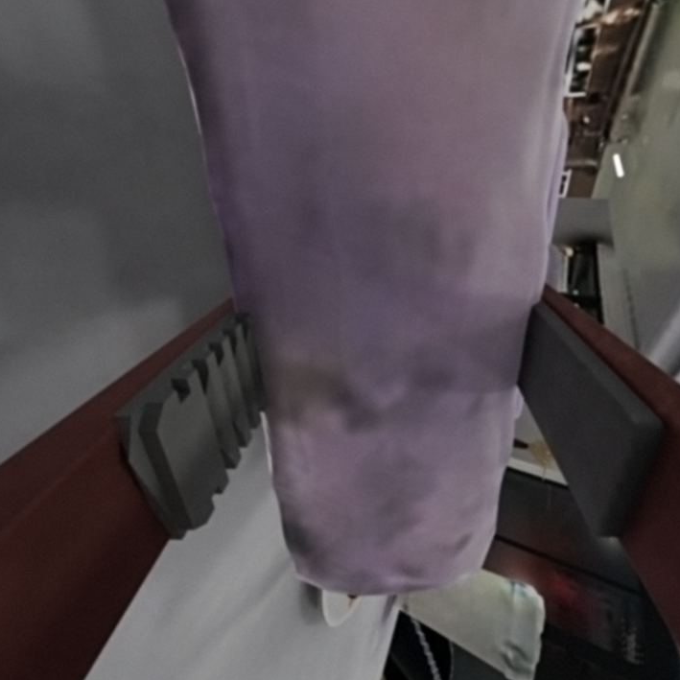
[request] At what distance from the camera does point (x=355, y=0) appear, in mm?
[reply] That's 32 millimetres.
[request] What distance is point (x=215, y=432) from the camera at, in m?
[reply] I'd estimate 0.052 metres.
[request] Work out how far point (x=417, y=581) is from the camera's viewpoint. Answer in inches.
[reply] That's 3.6 inches.
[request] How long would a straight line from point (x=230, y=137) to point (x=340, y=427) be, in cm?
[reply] I get 5.1 centimetres.
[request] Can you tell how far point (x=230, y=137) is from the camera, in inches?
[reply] That's 1.7 inches.
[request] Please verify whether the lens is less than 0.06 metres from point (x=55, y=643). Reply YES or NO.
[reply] YES
